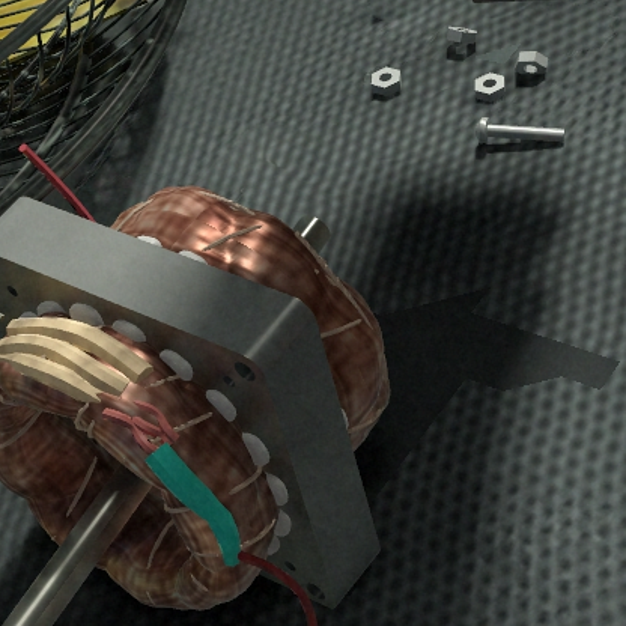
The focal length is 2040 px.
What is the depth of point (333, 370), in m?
0.412
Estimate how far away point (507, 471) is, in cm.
44.3
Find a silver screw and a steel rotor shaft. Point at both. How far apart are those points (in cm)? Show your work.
Silver screw: at (513, 133), depth ≈ 51.3 cm
Steel rotor shaft: at (74, 557), depth ≈ 40.7 cm
Difference in the image plane ≈ 14.4 cm
Depth difference = 51.3 − 40.7 = 10.6 cm
Total distance = √(difference in the image plane² + depth difference²) = √(14.4² + 10.6²) = 17.9 cm
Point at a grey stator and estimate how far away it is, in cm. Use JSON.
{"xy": [188, 375], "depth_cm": 39.7}
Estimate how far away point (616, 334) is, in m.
0.461
